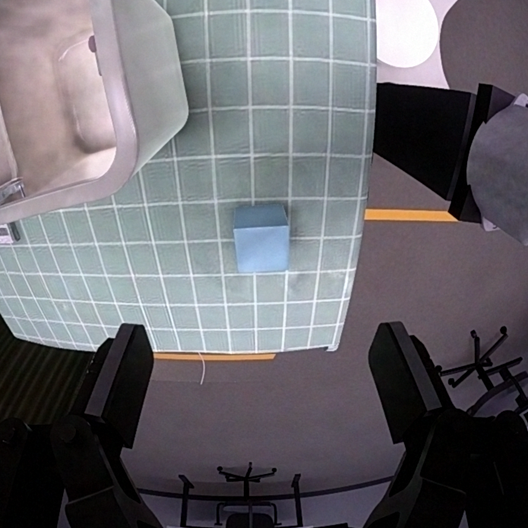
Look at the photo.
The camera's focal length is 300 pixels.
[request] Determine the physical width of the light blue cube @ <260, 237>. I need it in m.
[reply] 0.051
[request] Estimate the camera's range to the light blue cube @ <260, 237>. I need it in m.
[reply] 0.277
